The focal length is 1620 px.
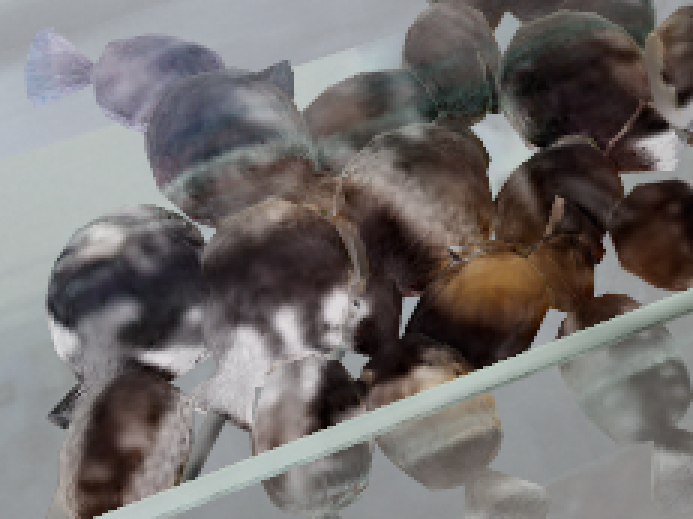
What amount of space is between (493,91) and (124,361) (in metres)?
0.075

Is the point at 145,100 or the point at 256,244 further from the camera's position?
the point at 145,100

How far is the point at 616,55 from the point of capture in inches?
9.89

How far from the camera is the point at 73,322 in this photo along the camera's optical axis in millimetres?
235

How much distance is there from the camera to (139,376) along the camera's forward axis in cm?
23.2

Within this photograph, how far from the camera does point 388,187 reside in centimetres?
23.8

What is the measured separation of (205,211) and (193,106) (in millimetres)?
16

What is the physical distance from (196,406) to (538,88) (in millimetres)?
71

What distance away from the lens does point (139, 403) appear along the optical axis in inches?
8.97

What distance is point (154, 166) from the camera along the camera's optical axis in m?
0.258

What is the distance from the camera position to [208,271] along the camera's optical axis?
23.6 centimetres

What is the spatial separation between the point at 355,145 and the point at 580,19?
0.041m

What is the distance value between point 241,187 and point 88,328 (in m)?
0.033

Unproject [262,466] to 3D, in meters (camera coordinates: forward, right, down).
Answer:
(0.177, -0.009, 0.022)

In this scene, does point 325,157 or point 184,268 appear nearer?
point 184,268

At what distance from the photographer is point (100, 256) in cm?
23.5

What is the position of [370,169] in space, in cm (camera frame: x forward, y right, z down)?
(24.1, 0.4, -1.3)

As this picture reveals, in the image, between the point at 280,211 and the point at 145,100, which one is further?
the point at 145,100

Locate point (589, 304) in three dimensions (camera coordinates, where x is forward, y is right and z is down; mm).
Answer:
(231, 35, 7)

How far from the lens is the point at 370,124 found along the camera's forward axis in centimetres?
25.8
